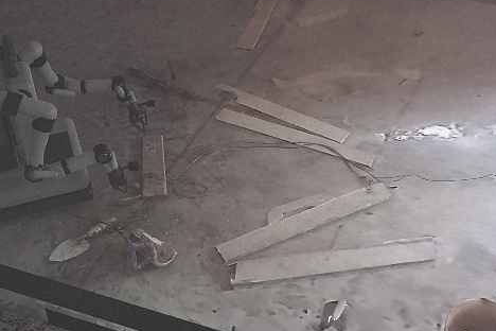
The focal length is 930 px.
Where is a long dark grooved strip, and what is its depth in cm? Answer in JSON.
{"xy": [172, 87], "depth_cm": 489.5}
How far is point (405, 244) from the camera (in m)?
4.06
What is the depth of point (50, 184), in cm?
408.9
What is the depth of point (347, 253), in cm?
402.0
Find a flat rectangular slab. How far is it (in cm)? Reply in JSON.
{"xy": [153, 175], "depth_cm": 437.3}
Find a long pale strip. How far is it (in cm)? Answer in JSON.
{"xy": [348, 264], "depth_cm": 396.9}
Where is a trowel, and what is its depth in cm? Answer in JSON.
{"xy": [67, 253], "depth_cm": 402.1}
